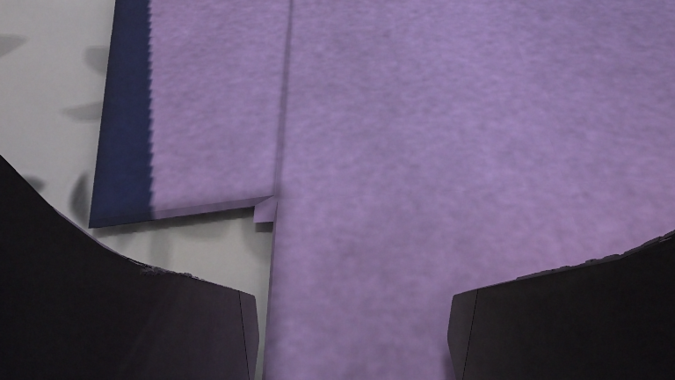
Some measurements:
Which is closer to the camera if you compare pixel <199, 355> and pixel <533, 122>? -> Pixel <199, 355>, it seems.
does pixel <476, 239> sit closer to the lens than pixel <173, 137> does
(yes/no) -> yes
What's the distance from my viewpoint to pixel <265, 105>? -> Depth: 17.0 centimetres.
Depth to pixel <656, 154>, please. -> It's roughly 14.8 centimetres from the lens.
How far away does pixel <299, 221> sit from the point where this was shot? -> It's 14.3 centimetres away.
